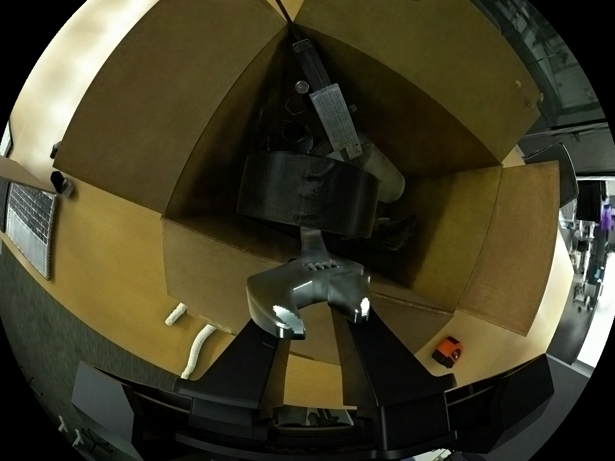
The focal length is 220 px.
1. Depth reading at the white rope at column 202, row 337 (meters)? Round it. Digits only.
0.33
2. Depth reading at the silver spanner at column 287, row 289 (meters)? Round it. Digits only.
0.06
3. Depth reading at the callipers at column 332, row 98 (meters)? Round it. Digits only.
0.16
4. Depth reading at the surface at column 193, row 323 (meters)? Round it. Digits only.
0.34
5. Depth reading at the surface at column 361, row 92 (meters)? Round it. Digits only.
0.17
